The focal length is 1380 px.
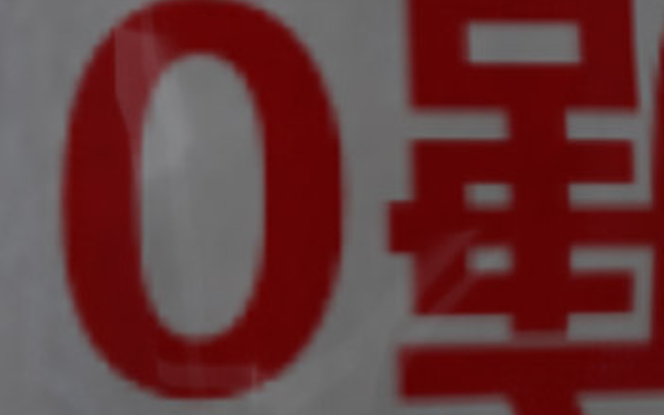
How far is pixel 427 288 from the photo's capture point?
4.1 centimetres

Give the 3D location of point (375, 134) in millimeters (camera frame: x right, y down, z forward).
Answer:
(1, -2, 42)

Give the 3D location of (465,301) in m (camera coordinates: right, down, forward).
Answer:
(0.004, 0.003, 0.042)

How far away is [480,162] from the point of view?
4.2cm

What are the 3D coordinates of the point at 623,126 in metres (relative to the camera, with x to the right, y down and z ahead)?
(0.009, -0.002, 0.042)

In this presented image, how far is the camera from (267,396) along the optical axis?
0.133 ft

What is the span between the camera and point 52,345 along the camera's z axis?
42 mm

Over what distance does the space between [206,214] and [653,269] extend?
1.4 centimetres

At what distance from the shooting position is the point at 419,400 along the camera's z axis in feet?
0.14

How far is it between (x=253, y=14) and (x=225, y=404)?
0.46 inches

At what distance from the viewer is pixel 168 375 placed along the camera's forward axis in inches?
1.61

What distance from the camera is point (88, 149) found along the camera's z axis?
4.2cm

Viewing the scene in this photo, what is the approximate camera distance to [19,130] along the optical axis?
0.04m

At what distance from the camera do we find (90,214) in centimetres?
4.2
